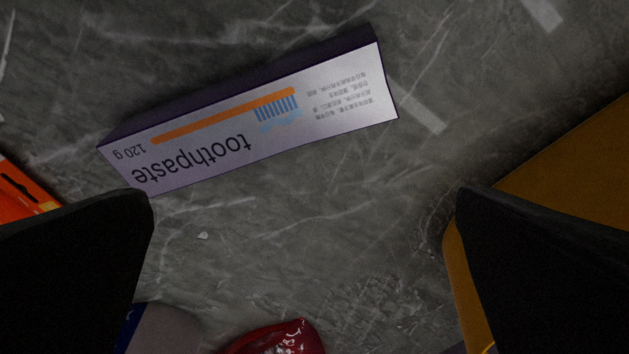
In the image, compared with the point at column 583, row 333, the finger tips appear higher.
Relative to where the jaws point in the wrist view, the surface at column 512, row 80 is 53 millimetres up.
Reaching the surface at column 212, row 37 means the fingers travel 65 millimetres to the left, 79 millimetres up and 142 millimetres forward.
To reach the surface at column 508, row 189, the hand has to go right.
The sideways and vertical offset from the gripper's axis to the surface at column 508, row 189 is 152 millimetres to the right and 28 millimetres down.
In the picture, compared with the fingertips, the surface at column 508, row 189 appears higher.
